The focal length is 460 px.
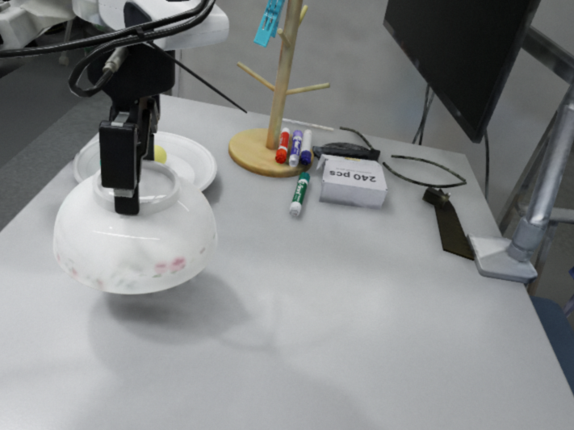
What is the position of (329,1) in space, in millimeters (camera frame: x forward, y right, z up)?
(1408, 131, 654)

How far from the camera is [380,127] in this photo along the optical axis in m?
1.632

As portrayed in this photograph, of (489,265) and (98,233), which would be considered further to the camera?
(489,265)

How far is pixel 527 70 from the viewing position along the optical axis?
1471 millimetres

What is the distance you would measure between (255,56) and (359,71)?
349 mm

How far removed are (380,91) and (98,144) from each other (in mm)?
1044

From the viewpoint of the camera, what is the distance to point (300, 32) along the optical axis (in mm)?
1470

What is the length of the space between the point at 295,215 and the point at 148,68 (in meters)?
0.419

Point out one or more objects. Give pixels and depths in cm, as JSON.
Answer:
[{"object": "wooden stand", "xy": [261, 150], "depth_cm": 88.6}, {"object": "green marker", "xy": [296, 209], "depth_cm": 75.1}, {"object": "white bowl", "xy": [98, 235], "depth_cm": 43.9}, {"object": "white cardboard box", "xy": [362, 192], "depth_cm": 79.6}]

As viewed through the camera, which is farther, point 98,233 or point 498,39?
point 498,39

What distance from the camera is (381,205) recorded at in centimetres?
81.3

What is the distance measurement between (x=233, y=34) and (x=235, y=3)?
0.307 ft

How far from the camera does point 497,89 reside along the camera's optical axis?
664 mm

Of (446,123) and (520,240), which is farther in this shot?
(446,123)

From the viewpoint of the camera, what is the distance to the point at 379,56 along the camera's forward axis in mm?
1489

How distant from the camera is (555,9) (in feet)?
4.466

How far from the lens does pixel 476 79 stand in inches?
28.25

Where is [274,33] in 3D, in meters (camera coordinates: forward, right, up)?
(0.816, -0.023, 0.322)
